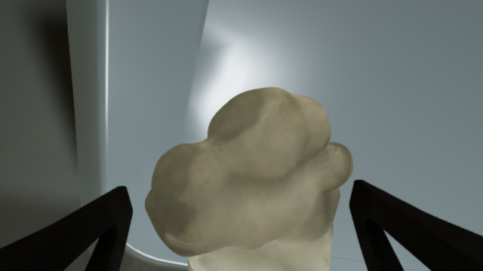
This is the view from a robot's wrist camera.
**From the wrist camera, does pixel x=33, y=95 show up left or right of the gripper? Use a full sentence.**
In the photo, pixel x=33, y=95 is found to the left of the gripper.

**From the wrist camera, does pixel x=7, y=228 show up left or right of the gripper? Use a full sentence.**
In the photo, pixel x=7, y=228 is found to the left of the gripper.

**From the wrist camera, does pixel x=23, y=65 show up left or right of the gripper? Use a full sentence.**
In the photo, pixel x=23, y=65 is found to the left of the gripper.

**Along the line the hand is pointing, how far ahead of the fingertips does pixel x=33, y=95 lie? Use a full sentence.**
The forward offset of pixel x=33, y=95 from the gripper's fingertips along the gripper's axis is 15 millimetres.

**Approach-axis distance from fingertips to pixel x=7, y=228, please. Use a full sentence.**
The along-axis distance from the fingertips to pixel x=7, y=228 works out to 15 millimetres.

**up or down, tool frame, gripper line to pixel x=33, y=95, how far
Use a full sentence.**
The vertical component of pixel x=33, y=95's offset from the gripper axis, in the wrist image, is 37 millimetres up.

**If I want the jaws centered on pixel x=7, y=228 vertically in the wrist view, how far up or down do I go? Use a full sentence.**
The TCP, moving up or down in the tool frame to center on pixel x=7, y=228, needs to go 34 millimetres down.

